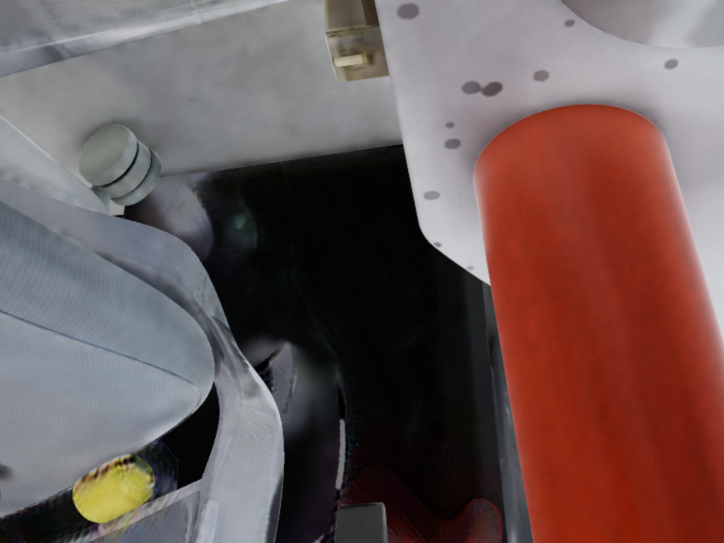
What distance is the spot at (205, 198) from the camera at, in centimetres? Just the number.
106.2

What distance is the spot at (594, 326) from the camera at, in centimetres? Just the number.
15.9

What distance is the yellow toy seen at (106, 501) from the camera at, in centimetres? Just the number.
63.9

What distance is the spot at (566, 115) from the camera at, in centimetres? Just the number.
17.8

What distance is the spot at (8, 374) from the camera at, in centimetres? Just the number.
53.0

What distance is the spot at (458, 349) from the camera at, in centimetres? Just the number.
91.8

